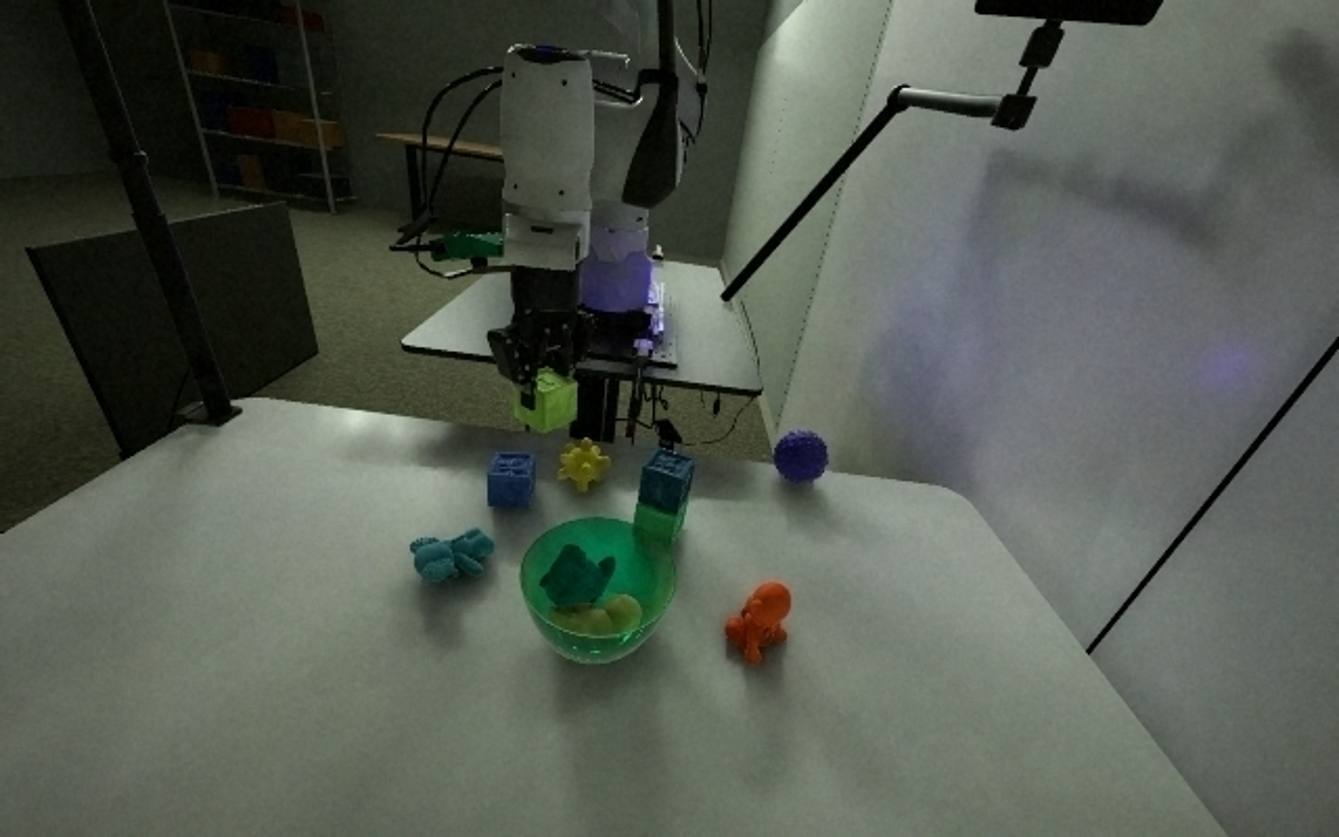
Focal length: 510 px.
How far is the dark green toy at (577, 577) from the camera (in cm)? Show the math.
Actual span ≈ 6.2 cm
Opposite edges: (552, 565), (604, 591)
Span in pixels = √((604 - 552)² + (591 - 565)²) = 58 px
Depth = focal length · actual span / span in pixels = 510 · 6.2 / 58 = 54.5 cm
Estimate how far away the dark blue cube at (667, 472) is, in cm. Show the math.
Actual span ≈ 7.4 cm
Opposite edges: (656, 508), (675, 452)
Span in pixels = √((675 - 656)² + (508 - 452)²) = 59 px
Depth = focal length · actual span / span in pixels = 510 · 7.4 / 59 = 64.0 cm
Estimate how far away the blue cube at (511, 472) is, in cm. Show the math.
Actual span ≈ 7.5 cm
Opposite edges: (511, 451), (511, 508)
Span in pixels = 508 - 451 = 57 px
Depth = focal length · actual span / span in pixels = 510 · 7.5 / 57 = 67.1 cm
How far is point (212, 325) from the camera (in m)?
1.71
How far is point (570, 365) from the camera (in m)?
0.61
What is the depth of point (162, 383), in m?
1.55
